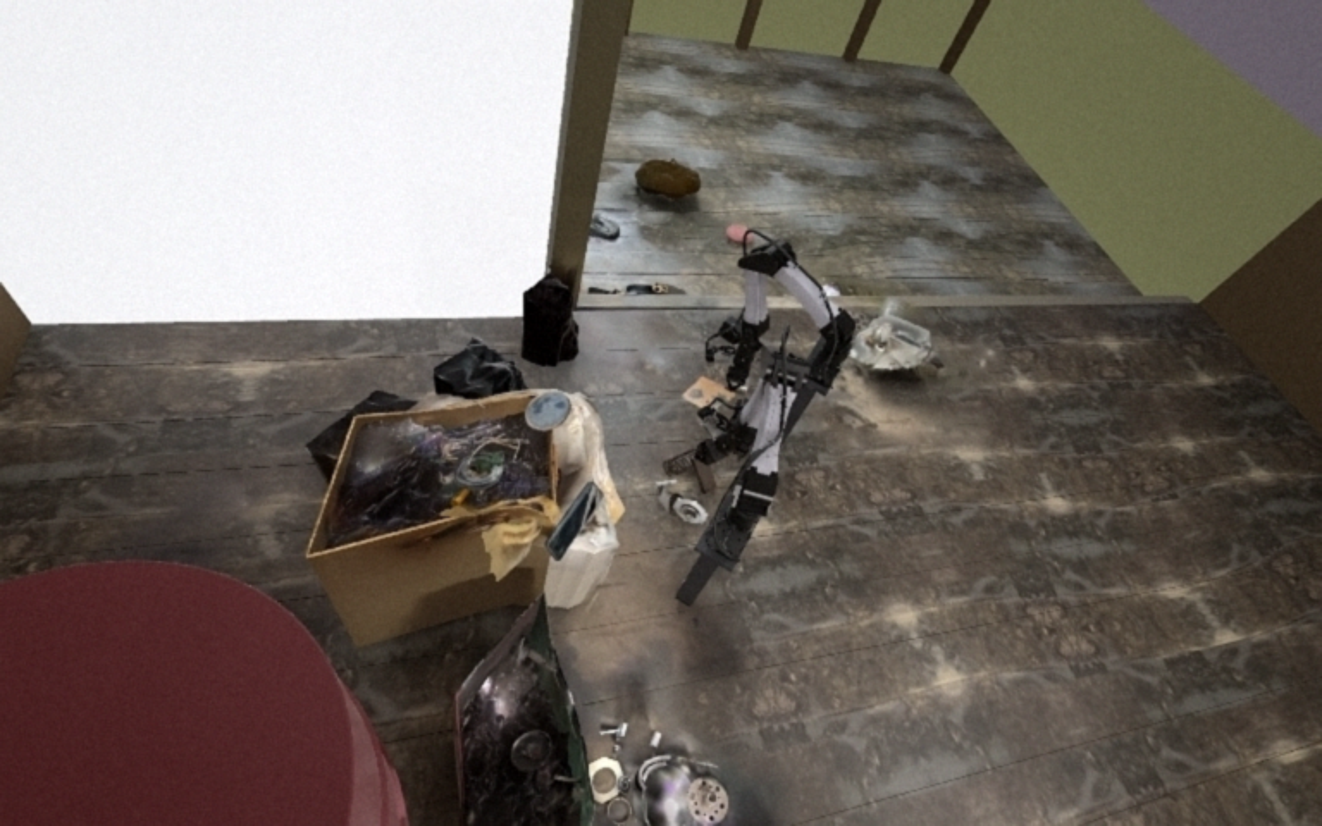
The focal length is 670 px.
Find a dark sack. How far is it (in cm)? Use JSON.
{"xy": [539, 343], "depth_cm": 215.3}
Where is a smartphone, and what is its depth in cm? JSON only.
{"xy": [584, 505], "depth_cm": 143.1}
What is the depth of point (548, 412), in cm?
148.2
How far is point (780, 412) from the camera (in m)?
1.425
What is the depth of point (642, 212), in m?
3.151
